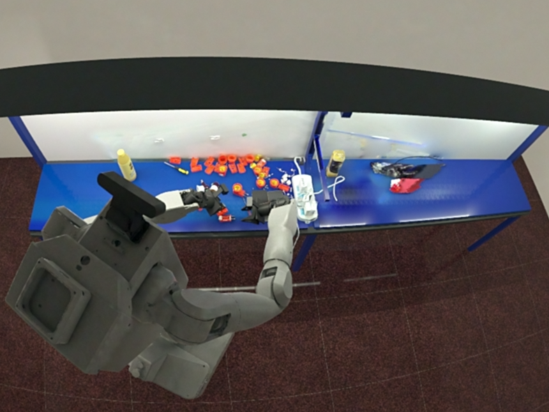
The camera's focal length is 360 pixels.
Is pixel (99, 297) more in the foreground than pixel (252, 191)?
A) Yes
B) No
A
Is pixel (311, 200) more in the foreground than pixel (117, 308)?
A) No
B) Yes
A
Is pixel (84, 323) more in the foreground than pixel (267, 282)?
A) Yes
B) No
A
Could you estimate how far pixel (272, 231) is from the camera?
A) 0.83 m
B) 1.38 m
B
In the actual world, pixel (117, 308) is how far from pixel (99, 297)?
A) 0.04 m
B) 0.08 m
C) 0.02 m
A
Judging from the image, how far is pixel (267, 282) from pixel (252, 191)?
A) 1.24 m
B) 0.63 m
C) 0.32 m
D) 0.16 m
B
